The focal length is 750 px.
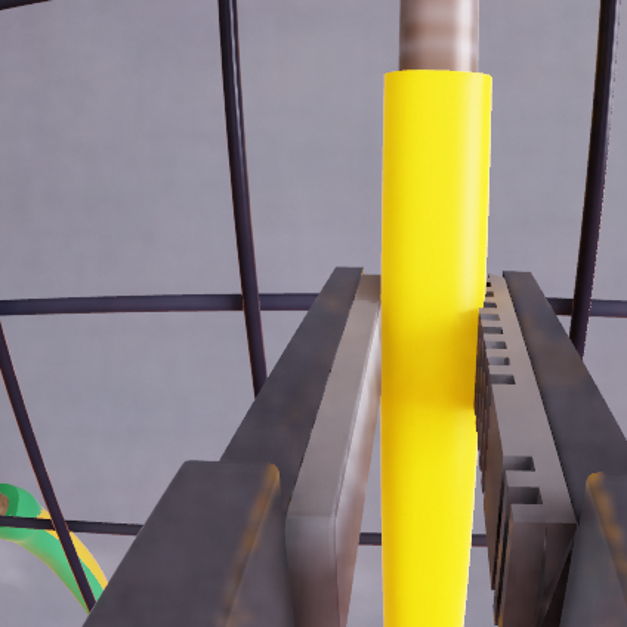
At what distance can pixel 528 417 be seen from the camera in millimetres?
54

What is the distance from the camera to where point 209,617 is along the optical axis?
0.030 metres

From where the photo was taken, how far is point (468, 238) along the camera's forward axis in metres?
0.078

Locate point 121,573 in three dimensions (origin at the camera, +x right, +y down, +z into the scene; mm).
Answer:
(-9, 12, 33)

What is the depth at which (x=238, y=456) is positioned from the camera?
50 mm

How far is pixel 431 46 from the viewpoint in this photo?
0.246ft

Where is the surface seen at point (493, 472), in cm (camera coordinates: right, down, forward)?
(1.4, 1.2, 5.6)

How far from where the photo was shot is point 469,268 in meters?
0.078

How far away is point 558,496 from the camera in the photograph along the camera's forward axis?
0.143 ft

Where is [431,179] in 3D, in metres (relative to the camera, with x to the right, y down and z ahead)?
(0.012, -0.014, 0.077)

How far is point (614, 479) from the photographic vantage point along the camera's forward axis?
0.038m

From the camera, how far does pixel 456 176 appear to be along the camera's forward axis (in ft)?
0.250
